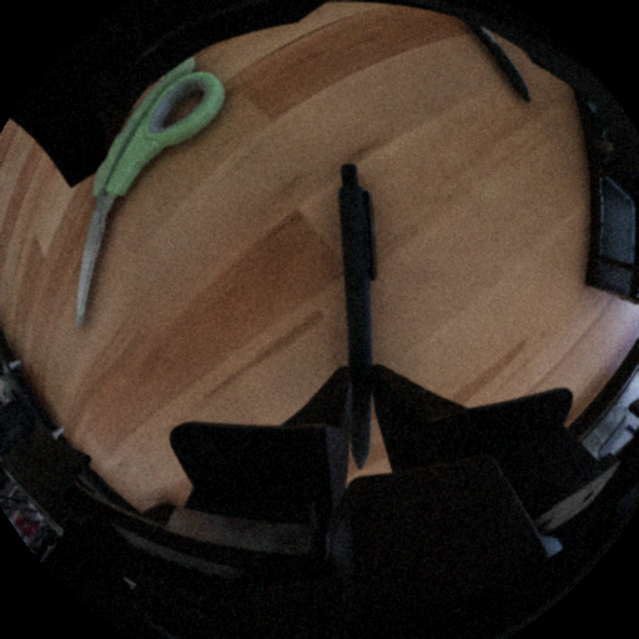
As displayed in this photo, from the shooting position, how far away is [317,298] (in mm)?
121

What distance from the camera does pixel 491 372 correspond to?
0.423 feet

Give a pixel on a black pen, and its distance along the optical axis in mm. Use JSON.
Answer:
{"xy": [362, 204], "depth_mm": 82}

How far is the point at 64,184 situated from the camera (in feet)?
0.334

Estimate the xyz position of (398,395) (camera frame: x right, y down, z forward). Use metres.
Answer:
(0.024, 0.023, 0.071)

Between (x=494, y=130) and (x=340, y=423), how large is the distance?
0.532 feet

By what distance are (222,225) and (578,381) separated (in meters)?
0.283

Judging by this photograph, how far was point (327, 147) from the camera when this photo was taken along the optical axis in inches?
3.94

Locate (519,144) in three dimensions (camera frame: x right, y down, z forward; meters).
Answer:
(0.116, -0.101, 0.089)

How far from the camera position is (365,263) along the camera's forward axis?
87 mm

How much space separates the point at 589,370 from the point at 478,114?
0.217 metres

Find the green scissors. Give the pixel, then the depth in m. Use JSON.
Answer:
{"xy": [140, 139], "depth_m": 0.088}

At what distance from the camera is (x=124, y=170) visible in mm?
93

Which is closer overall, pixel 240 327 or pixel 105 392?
pixel 240 327

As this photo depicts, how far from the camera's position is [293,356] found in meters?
0.130

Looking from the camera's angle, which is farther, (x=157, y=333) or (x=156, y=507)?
(x=156, y=507)

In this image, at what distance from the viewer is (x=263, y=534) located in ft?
0.095

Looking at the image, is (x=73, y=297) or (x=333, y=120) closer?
(x=333, y=120)
